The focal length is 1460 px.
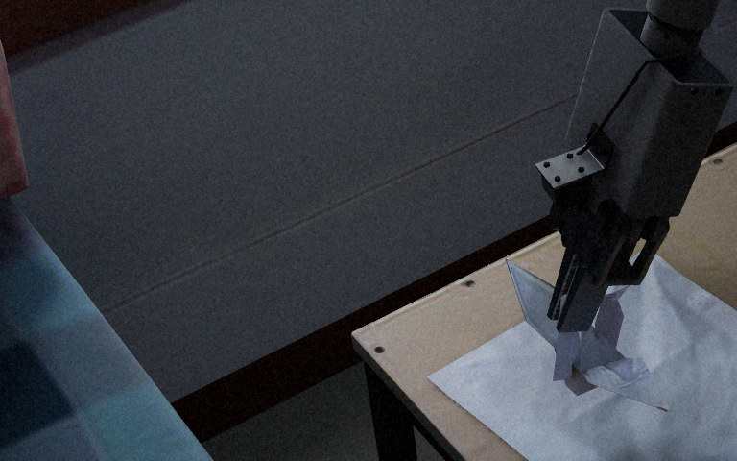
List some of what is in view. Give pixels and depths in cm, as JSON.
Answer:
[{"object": "origami crane", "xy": [585, 367], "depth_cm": 101.4}]

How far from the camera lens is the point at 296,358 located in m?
2.02

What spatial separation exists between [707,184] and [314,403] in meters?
0.92

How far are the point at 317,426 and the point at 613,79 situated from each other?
119.3 cm

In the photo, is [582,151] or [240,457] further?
[240,457]

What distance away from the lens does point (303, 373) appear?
80.47 inches

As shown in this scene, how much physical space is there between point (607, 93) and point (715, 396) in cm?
28.0

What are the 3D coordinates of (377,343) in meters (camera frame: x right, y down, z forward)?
(0.007, 0.088, 1.144)

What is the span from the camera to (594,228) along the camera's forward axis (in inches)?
36.44

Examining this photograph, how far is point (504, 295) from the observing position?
1.17 m

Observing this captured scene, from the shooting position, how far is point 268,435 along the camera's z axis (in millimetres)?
2006

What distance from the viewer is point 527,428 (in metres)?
1.06

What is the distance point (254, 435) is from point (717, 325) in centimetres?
101.0

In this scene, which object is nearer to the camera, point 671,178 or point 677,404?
point 671,178

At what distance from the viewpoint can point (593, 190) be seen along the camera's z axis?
93.4 cm

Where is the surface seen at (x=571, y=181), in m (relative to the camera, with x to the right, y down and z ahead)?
(0.124, -0.030, 0.896)

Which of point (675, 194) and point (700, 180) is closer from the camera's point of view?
point (675, 194)

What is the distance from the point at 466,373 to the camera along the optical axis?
110.6 centimetres
